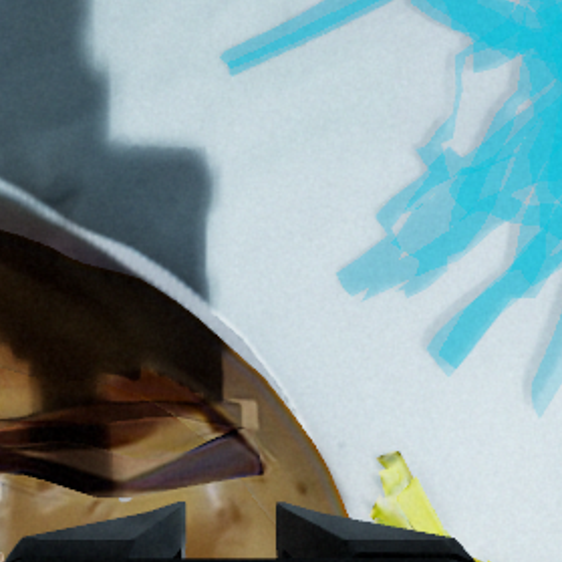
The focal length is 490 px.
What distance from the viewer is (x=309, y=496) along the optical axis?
0.21 meters

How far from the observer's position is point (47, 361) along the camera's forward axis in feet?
0.66

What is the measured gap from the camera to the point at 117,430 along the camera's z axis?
0.21 m

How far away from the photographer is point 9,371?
203 millimetres

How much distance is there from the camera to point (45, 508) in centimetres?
22.2

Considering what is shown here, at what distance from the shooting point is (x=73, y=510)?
0.720 ft

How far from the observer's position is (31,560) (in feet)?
0.23

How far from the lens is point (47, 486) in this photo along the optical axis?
0.22 metres

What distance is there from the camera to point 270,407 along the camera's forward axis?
0.20 metres
